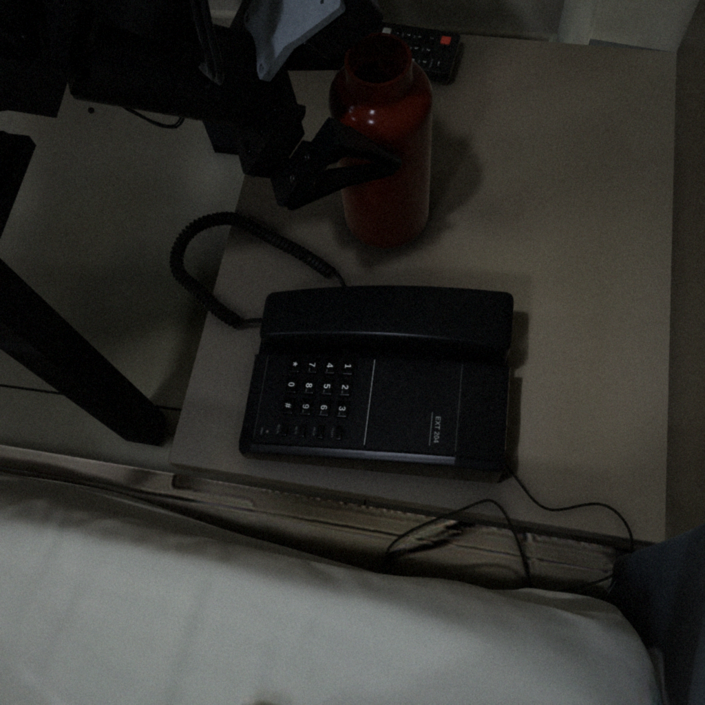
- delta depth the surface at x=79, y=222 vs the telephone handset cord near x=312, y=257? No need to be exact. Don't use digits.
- Forty-nine centimetres
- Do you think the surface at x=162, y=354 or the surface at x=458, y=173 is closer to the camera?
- The surface at x=458, y=173
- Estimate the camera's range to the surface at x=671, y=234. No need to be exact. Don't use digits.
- Sixty-four centimetres
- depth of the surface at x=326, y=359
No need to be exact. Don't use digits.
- Fifty-eight centimetres
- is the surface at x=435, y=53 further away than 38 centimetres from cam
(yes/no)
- Yes
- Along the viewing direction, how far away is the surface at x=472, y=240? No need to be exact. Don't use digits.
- Sixty-five centimetres
